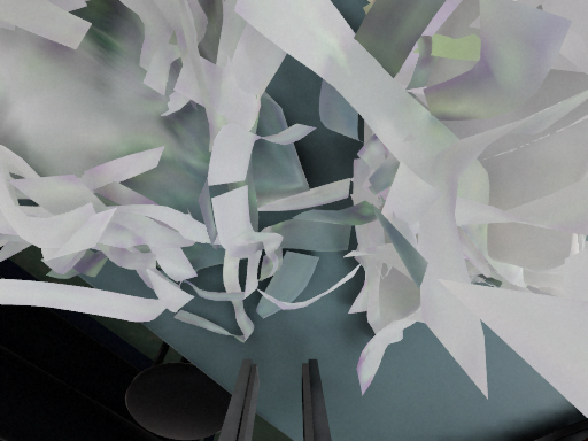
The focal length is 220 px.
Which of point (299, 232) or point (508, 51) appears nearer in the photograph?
point (508, 51)

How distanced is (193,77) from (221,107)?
0.041ft

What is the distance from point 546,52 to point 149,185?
0.112 m

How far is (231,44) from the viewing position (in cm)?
6.6

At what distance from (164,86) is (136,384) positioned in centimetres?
82.7

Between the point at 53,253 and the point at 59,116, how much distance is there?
43 millimetres

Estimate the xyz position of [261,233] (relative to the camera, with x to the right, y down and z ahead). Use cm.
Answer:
(-1.3, 0.5, 8.8)

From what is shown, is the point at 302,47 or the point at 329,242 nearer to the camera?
the point at 302,47

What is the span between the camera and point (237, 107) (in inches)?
2.76

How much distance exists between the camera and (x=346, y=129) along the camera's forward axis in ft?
0.216

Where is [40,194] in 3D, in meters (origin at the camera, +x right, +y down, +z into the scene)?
(-0.046, -0.005, 0.040)

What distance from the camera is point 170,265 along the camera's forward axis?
0.090m

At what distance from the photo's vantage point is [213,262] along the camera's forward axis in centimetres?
12.0

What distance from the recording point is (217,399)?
62.3cm

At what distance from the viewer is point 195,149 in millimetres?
94

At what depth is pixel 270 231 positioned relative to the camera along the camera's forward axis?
0.348 ft

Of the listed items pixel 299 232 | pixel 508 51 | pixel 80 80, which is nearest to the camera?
pixel 508 51
